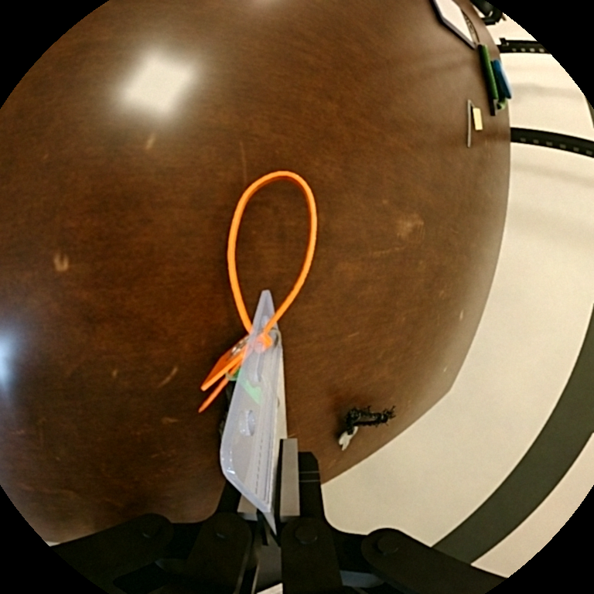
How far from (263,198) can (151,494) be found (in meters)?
0.179

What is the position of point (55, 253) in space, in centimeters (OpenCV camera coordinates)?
(-7.6, -1.4, 4.8)

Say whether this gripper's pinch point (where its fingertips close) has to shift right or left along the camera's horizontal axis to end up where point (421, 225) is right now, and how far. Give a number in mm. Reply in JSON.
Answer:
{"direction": "right", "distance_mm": 90}

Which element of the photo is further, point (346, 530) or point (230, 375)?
point (346, 530)

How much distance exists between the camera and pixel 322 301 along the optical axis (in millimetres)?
115

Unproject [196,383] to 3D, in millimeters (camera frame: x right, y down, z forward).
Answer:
(-42, 37, 92)

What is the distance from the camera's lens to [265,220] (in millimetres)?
86

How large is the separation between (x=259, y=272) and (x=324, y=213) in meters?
0.037

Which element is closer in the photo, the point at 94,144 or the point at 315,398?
the point at 94,144

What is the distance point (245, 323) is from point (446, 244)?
0.591 feet

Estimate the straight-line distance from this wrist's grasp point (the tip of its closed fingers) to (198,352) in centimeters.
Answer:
5.4

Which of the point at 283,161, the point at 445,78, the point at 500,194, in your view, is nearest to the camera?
the point at 283,161

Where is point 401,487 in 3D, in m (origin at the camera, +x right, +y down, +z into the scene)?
(0.493, 0.898, 0.816)

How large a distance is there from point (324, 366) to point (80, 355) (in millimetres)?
120

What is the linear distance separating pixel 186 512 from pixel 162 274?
18.2 centimetres

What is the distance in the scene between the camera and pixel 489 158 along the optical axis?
0.192m

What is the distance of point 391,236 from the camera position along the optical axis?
0.418 ft

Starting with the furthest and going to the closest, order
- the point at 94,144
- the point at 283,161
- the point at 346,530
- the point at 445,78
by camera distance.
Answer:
the point at 346,530 → the point at 445,78 → the point at 283,161 → the point at 94,144

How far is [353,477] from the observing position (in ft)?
3.366

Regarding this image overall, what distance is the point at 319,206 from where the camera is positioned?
9.6cm

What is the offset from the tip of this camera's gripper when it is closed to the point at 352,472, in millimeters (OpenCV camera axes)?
(305, 878, 967)

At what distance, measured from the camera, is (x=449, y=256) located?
0.181 meters

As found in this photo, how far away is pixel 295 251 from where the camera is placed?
9.7 centimetres

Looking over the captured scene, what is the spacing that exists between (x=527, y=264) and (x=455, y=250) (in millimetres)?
923

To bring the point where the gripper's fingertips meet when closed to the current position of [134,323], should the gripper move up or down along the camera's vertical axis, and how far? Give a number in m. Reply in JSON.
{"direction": "up", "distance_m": 0.054}

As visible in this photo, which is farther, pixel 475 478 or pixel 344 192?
pixel 475 478

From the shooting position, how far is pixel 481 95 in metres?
0.151
